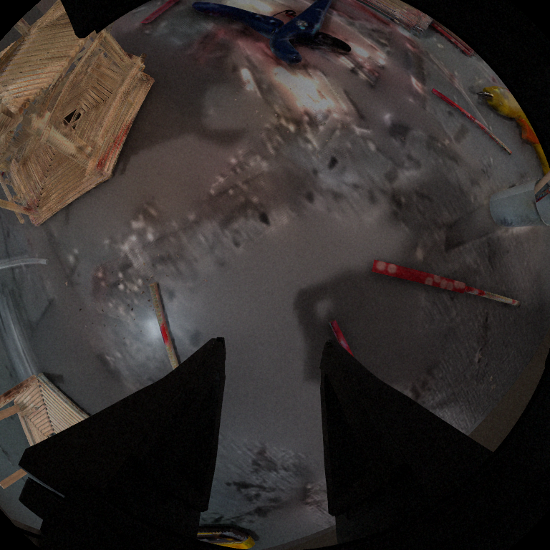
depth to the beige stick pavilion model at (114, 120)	14.2 cm
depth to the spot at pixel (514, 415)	87.6 cm
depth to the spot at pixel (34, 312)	16.2 cm
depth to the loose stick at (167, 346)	15.6 cm
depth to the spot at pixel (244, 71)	16.2 cm
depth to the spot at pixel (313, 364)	16.0 cm
